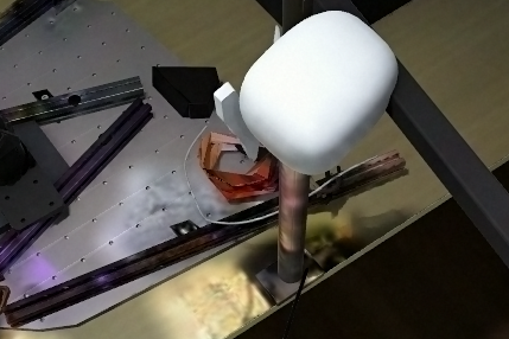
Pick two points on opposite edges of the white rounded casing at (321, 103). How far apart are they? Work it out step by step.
Physical span ≈ 8.3 cm
Edges: (265, 51), (360, 139)
Span in the image = √((360 − 265)² + (139 − 51)²) = 129 px
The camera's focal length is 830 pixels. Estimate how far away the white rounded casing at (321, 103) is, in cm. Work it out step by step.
Distance from the camera = focal length × physical span ÷ span in the image = 830 × 8.3 ÷ 129 = 53.4 cm
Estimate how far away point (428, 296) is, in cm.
193.6
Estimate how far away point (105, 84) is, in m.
1.12
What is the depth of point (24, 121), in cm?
110.4
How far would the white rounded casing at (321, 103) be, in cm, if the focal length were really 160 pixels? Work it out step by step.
Distance from the camera = focal length × physical span ÷ span in the image = 160 × 8.3 ÷ 129 = 10.3 cm
